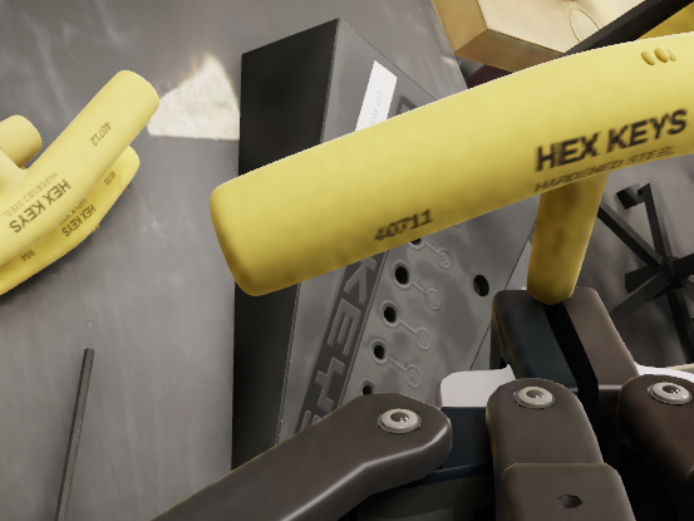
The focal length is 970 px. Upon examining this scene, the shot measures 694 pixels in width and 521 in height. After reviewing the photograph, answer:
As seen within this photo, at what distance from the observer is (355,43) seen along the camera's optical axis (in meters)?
0.385

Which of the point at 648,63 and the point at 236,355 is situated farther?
the point at 236,355

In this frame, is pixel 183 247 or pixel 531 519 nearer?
pixel 531 519

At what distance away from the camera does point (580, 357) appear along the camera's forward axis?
0.478ft

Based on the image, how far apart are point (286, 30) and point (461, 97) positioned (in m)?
0.325

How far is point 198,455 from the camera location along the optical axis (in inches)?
12.20

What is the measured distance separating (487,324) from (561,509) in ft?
0.974

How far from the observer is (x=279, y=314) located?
1.091 feet

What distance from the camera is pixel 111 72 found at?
1.156 feet

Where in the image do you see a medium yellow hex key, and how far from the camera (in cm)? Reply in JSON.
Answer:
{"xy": [19, 202], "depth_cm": 26.5}

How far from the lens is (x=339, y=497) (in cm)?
10.6

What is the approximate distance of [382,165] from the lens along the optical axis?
0.121m

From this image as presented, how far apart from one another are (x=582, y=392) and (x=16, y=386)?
18.6cm

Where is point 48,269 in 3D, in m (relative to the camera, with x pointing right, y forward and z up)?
(-0.093, 0.300, -0.003)

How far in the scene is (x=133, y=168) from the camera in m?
0.325

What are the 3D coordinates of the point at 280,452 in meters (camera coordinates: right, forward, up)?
(-0.008, 0.112, -0.022)

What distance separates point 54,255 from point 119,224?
0.039 meters
